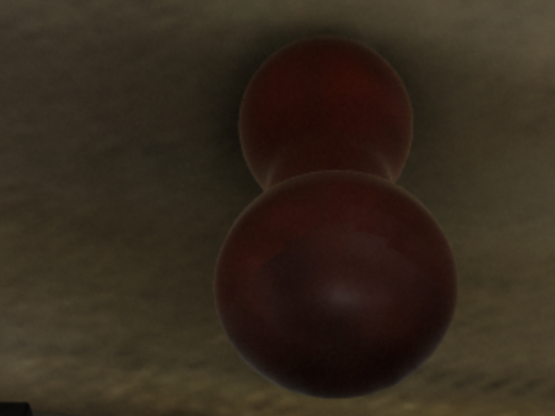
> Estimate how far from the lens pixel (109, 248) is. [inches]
Roughly 7.1 inches.
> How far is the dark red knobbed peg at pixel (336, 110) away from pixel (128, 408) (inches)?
Roughly 3.2 inches.
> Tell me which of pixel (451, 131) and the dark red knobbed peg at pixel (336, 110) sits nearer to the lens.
The dark red knobbed peg at pixel (336, 110).
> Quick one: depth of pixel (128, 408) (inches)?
Roughly 7.8 inches.
